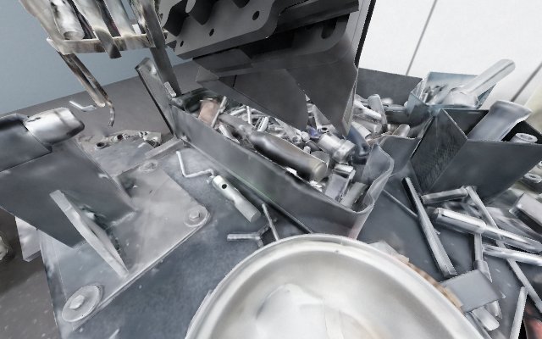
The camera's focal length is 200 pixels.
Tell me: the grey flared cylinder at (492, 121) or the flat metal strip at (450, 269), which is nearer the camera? Comparing the grey flared cylinder at (492, 121) and the flat metal strip at (450, 269), the smaller distance from the camera belongs to the flat metal strip.
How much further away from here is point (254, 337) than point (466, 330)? The range offset of point (254, 337) beyond point (466, 330) is 0.054 metres.
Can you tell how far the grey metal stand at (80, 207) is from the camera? The camera sees the grey metal stand at (80, 207) at a depth of 0.242 metres.
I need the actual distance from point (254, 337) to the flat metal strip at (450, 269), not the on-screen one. As the crow flies, point (254, 337) to the flat metal strip at (450, 269) is 0.215 metres.
